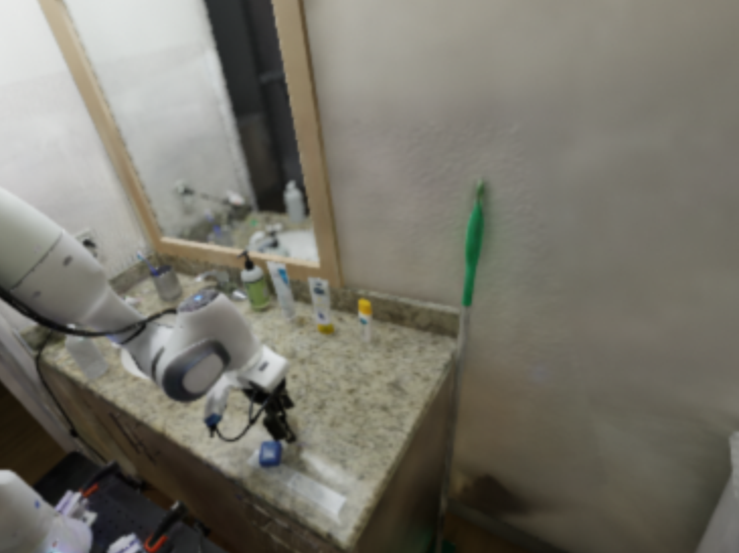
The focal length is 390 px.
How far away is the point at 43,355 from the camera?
1049mm

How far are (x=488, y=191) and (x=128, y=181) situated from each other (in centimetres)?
116.4

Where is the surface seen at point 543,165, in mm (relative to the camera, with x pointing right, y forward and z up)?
(268, 753, 171)

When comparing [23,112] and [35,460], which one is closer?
[23,112]

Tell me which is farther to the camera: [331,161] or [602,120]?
[331,161]

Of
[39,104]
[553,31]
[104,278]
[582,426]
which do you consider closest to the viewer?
[104,278]

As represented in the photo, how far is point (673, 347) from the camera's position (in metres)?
0.812

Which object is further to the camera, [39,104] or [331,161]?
[39,104]

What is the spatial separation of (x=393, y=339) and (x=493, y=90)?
55.2 centimetres

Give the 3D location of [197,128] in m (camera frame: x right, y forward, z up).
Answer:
(-0.476, 1.041, 0.386)

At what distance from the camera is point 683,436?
88.9 centimetres

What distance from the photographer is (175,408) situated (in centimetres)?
84.0

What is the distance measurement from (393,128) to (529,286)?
0.411m

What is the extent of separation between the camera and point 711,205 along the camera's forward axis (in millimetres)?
692

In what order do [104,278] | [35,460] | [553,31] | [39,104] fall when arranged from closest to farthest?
[104,278], [553,31], [39,104], [35,460]

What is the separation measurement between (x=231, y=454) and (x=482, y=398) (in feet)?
2.185

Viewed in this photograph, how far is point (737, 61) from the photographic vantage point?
2.016 ft

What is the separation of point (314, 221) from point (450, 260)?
0.339m

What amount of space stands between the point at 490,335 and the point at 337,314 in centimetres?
39.8

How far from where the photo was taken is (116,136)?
119.2cm

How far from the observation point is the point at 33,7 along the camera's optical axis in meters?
1.039

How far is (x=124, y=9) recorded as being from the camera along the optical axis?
952 millimetres

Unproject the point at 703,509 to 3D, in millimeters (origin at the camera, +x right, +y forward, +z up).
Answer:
(699, 954, -520)
